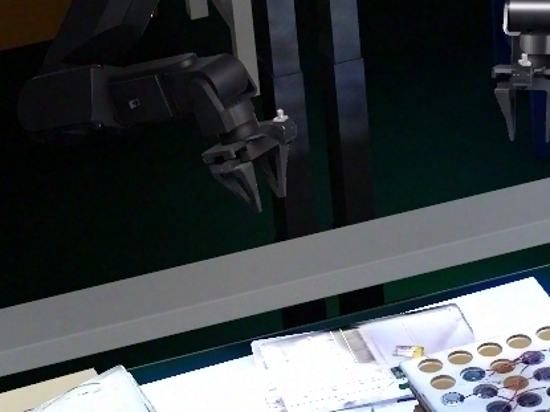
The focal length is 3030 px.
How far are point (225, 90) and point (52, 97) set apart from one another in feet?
1.00

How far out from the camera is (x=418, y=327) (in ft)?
13.44

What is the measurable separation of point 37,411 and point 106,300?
3.779ft

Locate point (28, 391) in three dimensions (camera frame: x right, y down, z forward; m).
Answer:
(-0.330, 0.248, 4.053)

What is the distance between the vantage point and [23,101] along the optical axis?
4239 mm

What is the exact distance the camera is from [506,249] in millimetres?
2783

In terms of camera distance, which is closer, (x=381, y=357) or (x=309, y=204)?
(x=381, y=357)

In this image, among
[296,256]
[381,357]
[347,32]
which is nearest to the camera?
[296,256]

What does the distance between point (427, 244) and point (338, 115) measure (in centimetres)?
172.7

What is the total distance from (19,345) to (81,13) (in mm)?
1563

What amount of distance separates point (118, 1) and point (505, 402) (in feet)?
2.67

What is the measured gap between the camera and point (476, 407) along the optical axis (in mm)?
3768

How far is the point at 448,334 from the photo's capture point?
4.07 metres

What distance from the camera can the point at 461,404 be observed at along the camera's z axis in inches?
148.62

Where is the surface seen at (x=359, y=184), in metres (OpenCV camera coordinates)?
(0.127, -0.032, 4.551)

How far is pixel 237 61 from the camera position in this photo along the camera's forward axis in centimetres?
402.7

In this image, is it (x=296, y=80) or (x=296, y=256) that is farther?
(x=296, y=80)

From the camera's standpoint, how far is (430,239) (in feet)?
9.08

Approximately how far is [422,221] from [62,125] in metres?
1.45

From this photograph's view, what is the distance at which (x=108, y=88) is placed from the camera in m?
4.15

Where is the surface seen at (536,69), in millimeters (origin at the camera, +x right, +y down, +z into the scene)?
(351, -184, 4083)

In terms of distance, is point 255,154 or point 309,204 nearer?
point 255,154

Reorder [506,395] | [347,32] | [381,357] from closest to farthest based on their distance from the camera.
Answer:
[506,395] → [381,357] → [347,32]
